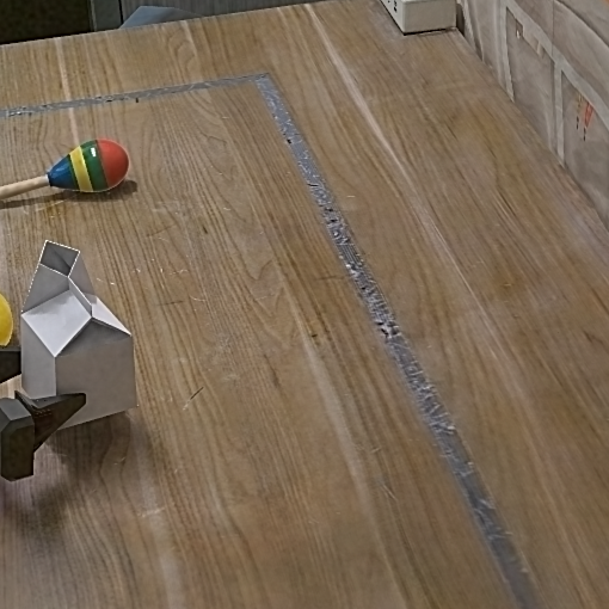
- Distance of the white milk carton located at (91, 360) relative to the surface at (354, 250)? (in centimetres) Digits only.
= 41
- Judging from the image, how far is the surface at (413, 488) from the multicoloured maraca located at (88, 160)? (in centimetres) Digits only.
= 63
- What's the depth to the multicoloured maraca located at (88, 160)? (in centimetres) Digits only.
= 179
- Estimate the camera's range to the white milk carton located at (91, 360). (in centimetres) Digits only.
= 137
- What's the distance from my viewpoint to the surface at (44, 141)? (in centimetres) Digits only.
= 194
